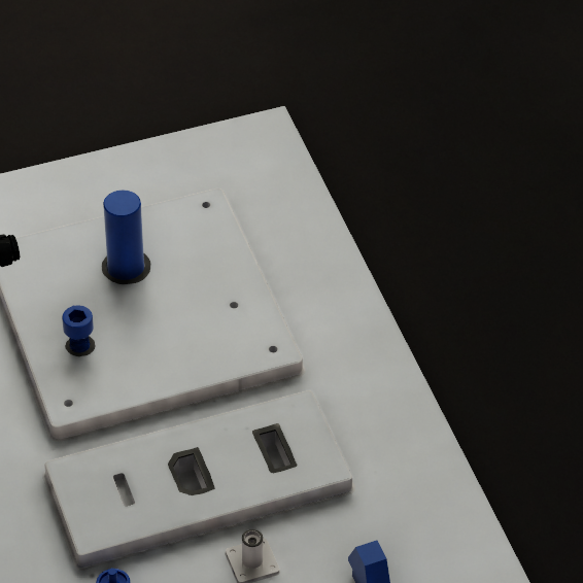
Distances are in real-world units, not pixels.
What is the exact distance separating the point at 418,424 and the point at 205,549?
10.9cm

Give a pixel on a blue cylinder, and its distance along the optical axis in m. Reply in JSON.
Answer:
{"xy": [125, 252], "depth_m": 0.985}

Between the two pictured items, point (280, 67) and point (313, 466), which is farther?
point (280, 67)

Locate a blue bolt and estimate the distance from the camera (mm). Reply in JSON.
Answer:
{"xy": [82, 327], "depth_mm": 954}

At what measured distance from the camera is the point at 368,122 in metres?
1.09

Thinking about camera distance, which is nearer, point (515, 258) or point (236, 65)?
point (515, 258)

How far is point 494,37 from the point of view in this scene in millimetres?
1128

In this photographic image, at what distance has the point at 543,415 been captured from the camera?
3.177 ft

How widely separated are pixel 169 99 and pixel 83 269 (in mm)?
129

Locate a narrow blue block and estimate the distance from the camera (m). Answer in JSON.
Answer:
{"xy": [366, 575], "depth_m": 0.878}

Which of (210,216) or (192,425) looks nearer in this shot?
(192,425)

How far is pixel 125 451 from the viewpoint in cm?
93.4

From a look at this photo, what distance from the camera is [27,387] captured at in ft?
3.17

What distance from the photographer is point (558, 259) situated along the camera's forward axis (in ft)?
3.38

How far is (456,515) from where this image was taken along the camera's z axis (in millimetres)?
924

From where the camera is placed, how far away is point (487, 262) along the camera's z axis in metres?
1.03

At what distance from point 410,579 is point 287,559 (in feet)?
0.16

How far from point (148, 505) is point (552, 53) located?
1.125 ft

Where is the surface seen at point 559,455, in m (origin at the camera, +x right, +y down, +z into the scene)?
(0.112, 0.069, 0.954)

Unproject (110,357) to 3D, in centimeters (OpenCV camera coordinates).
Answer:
(-7.7, 2.8, 96.7)
